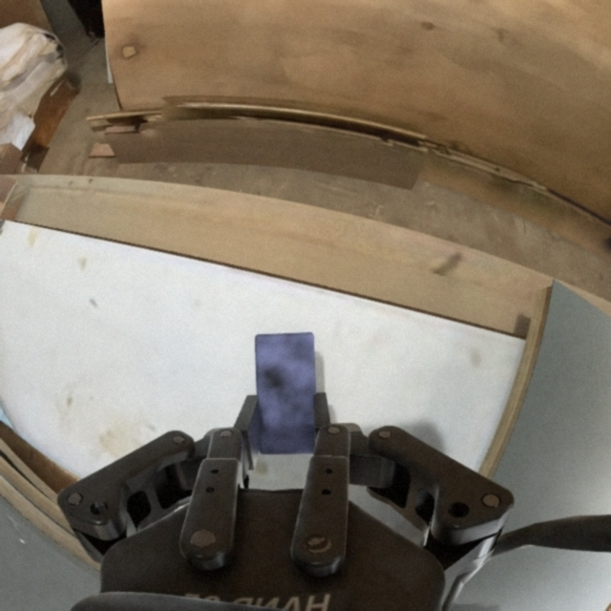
Q: Tell me the distance from the camera to point (458, 138). [millimetres] Answer in a sentence.
A: The camera's distance to point (458, 138) comes out to 874 millimeters.
Q: Need to know the nearer one: point (59, 444) or point (576, 168). Answer in a sentence.
A: Checking point (59, 444) against point (576, 168), the one with less depth is point (59, 444).
Q: Point (325, 222) or point (65, 571): which one is farther away from the camera? Answer in a sentence.
A: Of point (325, 222) and point (65, 571), the camera is farther from point (325, 222).
Q: between point (32, 353) and point (398, 218) which is further from camera
Answer in a sentence.
A: Looking at point (32, 353) and point (398, 218), the one further back is point (398, 218).
